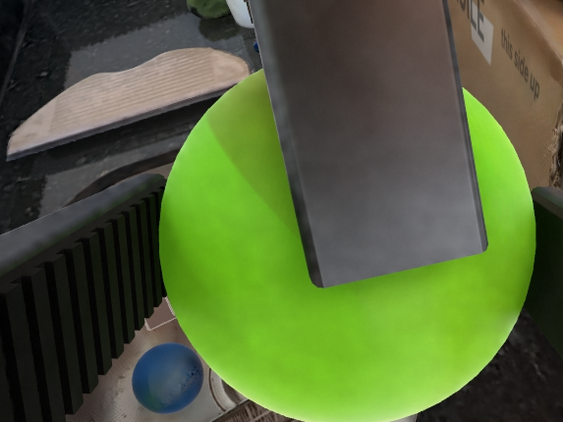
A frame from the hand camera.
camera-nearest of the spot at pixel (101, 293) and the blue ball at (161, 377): spot at pixel (101, 293)
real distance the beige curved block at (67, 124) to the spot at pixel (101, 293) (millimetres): 593
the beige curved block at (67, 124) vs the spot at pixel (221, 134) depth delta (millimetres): 533
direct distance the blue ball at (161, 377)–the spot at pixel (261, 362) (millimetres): 462
